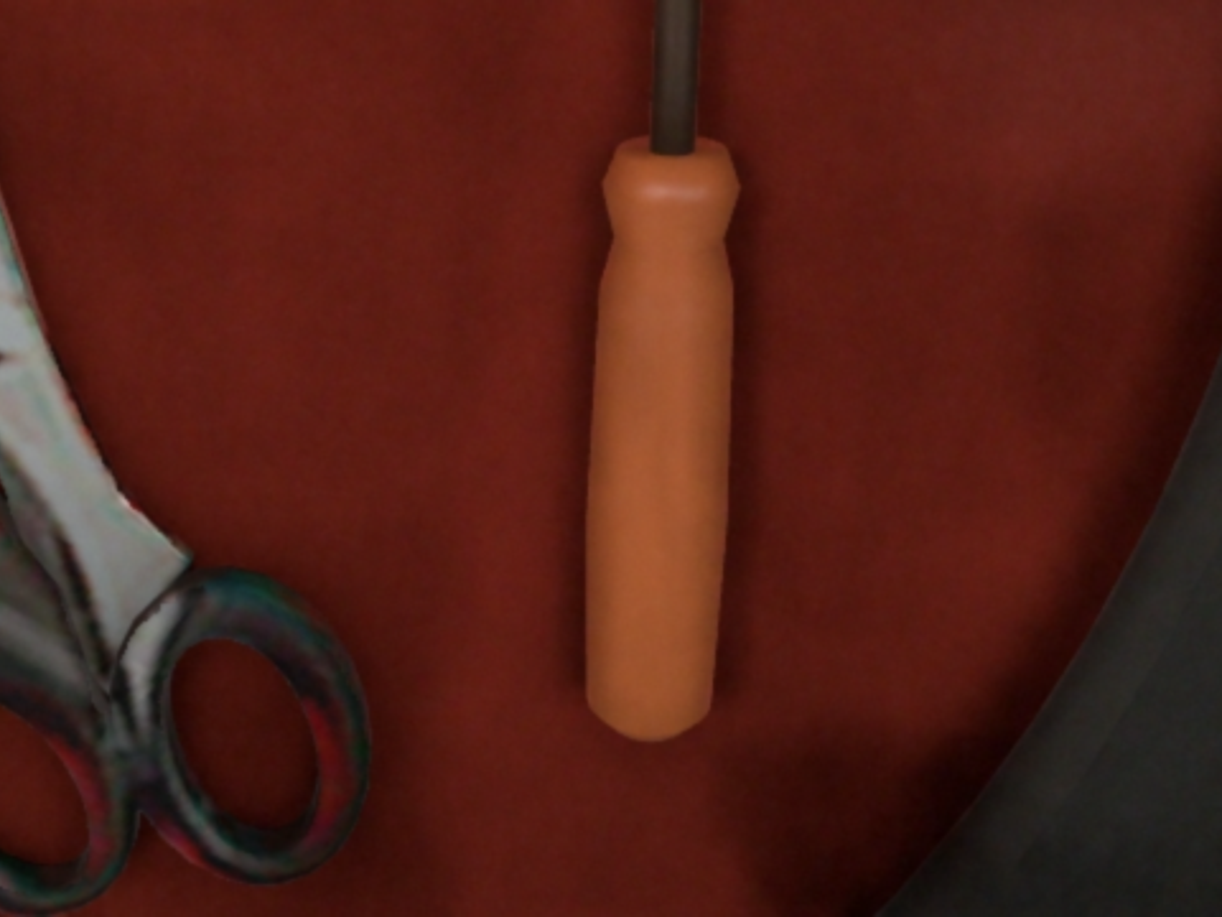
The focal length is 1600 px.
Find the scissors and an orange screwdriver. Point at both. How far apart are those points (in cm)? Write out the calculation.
Scissors: at (26, 594), depth ≈ 19.8 cm
Orange screwdriver: at (647, 582), depth ≈ 18.9 cm
Offset in the image plane ≈ 7.6 cm
Depth offset = 19.8 - 18.9 = 0.9 cm
Total distance = √(offset in the image plane² + depth offset²) = √(7.6² + 0.9²) = 7.7 cm
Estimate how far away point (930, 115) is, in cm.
18.1
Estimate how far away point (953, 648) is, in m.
0.217
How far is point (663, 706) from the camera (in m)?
0.198
